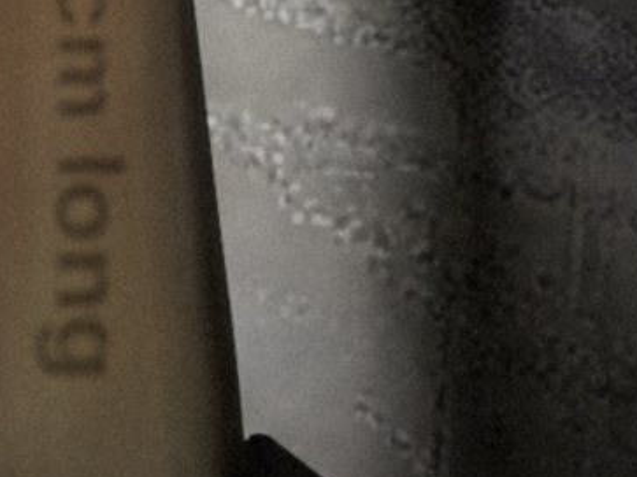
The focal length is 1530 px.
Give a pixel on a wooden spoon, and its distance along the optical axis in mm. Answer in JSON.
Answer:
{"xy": [118, 369], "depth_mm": 104}

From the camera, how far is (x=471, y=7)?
0.602 ft

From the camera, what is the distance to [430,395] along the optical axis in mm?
183

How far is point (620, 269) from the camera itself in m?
0.179

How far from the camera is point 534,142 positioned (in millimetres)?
181

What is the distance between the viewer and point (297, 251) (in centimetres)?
18.7

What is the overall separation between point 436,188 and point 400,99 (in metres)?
0.012

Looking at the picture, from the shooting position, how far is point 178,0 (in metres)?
0.118

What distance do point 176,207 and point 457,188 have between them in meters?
0.077

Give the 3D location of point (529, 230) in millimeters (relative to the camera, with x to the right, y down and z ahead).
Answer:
(24, -1, 181)

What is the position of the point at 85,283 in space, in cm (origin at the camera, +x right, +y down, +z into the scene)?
(-1.6, 0.3, 10.7)

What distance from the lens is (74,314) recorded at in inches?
4.17

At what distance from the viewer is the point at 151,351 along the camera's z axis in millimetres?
106
